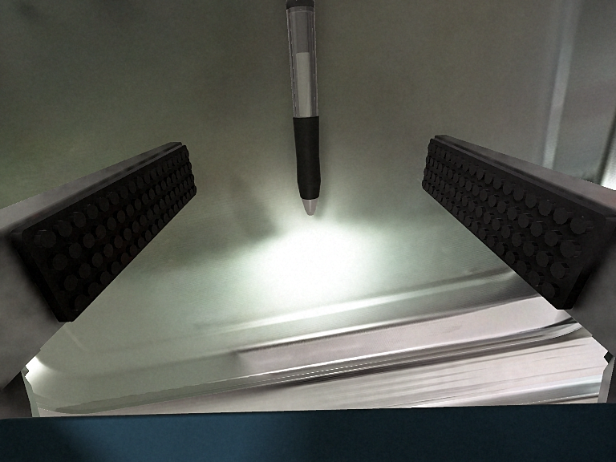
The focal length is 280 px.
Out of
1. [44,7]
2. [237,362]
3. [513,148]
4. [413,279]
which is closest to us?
[44,7]

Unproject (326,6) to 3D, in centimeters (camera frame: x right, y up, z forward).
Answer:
(0.8, 9.1, 11.5)

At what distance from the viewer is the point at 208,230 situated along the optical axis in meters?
0.16

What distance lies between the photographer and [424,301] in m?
0.19

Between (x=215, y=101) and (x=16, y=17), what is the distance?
8.1 cm

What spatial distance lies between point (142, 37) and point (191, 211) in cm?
7.9

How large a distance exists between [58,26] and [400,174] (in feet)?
0.53

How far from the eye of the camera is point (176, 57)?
122mm

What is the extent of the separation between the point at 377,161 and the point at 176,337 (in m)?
0.17

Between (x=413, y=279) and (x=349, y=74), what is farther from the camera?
(x=413, y=279)

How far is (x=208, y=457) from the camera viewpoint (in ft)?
0.06

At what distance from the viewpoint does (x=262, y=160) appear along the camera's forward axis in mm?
143

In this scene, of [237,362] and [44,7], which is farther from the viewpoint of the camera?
[237,362]

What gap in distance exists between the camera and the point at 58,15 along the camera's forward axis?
11.5 cm

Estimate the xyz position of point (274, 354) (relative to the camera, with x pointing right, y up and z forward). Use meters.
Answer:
(-0.023, -0.087, 0.201)

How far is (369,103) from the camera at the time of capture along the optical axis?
132mm

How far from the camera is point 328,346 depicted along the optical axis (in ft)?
0.65

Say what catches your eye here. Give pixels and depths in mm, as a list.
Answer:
- pen (308, 119): 122 mm
